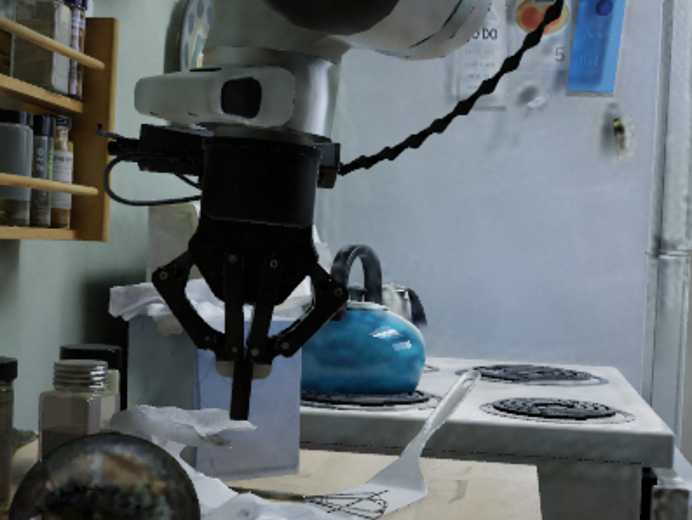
[request] which one closer to camera, the spot at pixel x=201, y=72 or the spot at pixel x=610, y=61?
[reply] The spot at pixel x=201, y=72
[request] Tell me how far it is between the spot at pixel x=663, y=95 and the spot at pixel x=201, y=72. A rough figure will do.
[reply] About 5 feet
[request] Checking: how far is the spot at pixel x=149, y=4 from my camera right now? A rough figure will do.
[reply] About 5 feet
[request] Give me the range from the camera to the spot at pixel x=506, y=269. A rough figure will do.
[reply] About 7 feet
